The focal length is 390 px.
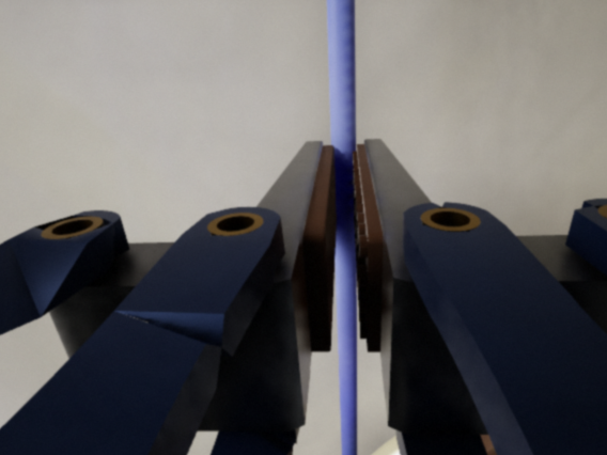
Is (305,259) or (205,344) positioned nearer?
(205,344)

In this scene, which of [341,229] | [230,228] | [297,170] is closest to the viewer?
[230,228]

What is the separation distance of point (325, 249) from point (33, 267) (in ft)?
0.104

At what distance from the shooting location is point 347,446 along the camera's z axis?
121 millimetres

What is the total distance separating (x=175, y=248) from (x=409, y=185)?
41 mm

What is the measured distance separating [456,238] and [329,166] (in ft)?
0.156

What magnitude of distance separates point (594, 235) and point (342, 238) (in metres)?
0.069

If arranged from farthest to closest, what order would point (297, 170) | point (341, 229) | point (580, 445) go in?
point (341, 229) > point (297, 170) > point (580, 445)

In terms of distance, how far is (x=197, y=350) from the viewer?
25 mm

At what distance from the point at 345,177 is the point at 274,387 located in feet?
0.206

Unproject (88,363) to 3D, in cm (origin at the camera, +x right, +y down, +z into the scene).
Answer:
(-1.3, 0.8, 2.4)

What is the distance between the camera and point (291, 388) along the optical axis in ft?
0.151

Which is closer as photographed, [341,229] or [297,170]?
[297,170]

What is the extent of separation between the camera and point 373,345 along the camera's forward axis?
5.7 centimetres

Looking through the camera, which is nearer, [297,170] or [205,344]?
[205,344]

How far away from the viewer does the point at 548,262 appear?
3.9 centimetres

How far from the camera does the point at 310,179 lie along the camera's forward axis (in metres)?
0.070

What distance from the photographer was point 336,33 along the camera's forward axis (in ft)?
0.293

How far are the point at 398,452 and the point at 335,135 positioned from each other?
0.144 m

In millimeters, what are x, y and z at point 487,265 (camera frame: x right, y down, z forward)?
(15, 3, 31)

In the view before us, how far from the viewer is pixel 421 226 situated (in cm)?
3.8

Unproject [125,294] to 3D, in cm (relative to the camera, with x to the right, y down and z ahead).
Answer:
(-1.9, 0.7, 4.2)

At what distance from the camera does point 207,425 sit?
4.9cm
